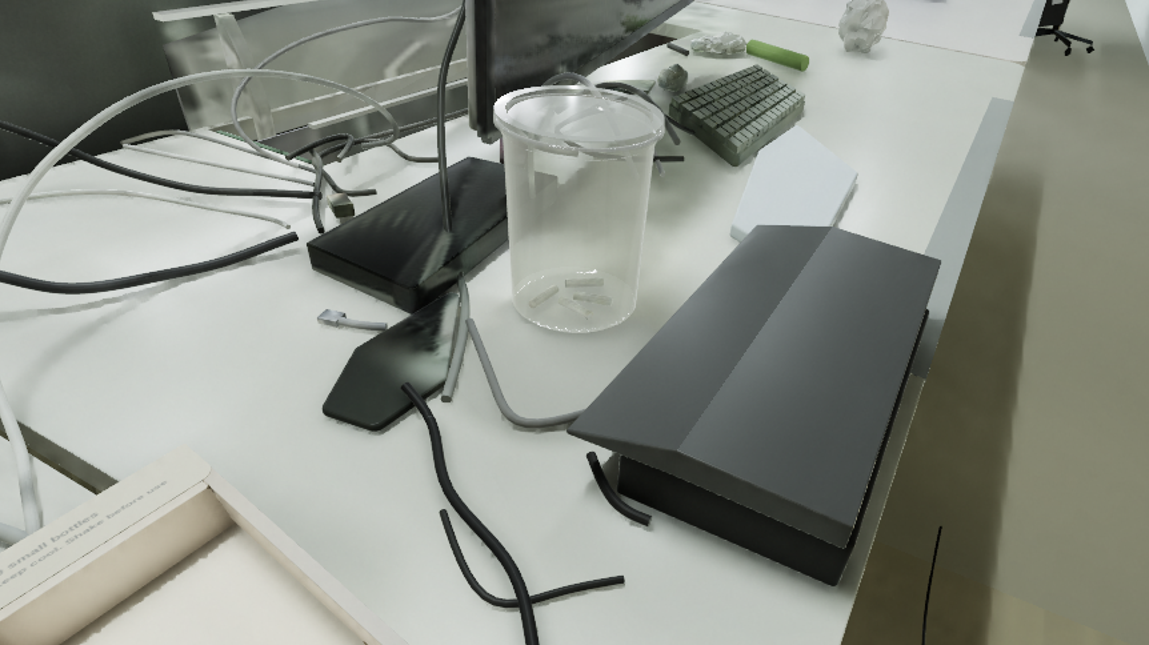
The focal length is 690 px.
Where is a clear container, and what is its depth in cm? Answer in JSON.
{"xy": [597, 223], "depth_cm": 43.4}
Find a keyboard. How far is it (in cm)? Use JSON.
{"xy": [721, 124], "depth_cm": 83.2}
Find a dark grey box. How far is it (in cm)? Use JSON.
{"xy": [736, 384], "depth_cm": 37.1}
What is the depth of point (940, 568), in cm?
127.6
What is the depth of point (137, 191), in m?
0.602
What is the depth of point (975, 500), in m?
1.426
